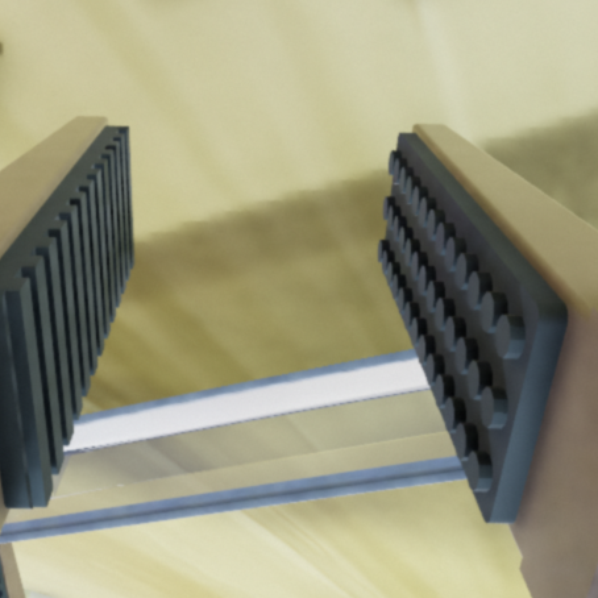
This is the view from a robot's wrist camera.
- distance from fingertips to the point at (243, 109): 6.3 cm.
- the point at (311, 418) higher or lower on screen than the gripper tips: Lower.
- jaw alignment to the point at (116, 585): 8.5 cm left / 35.0 cm down.
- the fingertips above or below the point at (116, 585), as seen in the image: Above.
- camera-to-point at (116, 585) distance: 50.8 cm.
